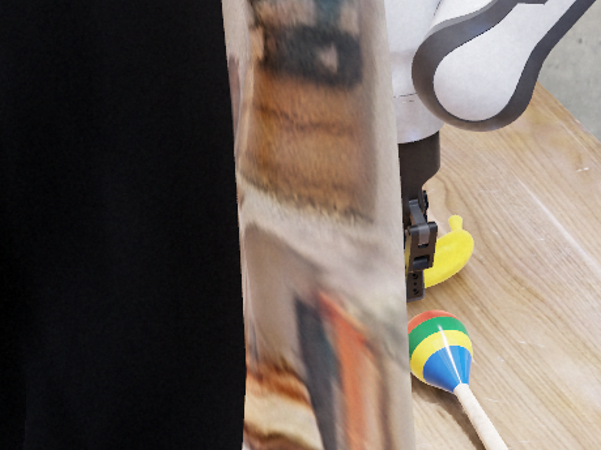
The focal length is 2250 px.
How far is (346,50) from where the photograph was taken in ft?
2.59

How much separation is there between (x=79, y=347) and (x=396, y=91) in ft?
2.73

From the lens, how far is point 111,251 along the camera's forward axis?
1.06 meters

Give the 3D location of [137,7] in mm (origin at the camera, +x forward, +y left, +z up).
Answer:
(944, 68, 91)

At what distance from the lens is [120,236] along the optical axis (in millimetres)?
1036

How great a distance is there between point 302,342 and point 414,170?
1.08 metres

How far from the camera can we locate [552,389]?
1.93 m

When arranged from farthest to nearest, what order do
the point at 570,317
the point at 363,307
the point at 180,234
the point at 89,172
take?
the point at 570,317 > the point at 89,172 > the point at 180,234 > the point at 363,307

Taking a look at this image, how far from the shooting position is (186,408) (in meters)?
0.99

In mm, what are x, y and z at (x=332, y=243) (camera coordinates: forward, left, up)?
(834, -12, -7)

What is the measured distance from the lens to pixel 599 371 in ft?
6.40

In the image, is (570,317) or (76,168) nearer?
(76,168)

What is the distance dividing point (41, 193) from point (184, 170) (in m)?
0.25

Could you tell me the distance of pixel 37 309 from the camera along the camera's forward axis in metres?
1.23

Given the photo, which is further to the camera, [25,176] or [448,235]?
[448,235]

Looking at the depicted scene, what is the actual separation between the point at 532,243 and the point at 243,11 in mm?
1306

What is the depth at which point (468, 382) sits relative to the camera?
1898mm
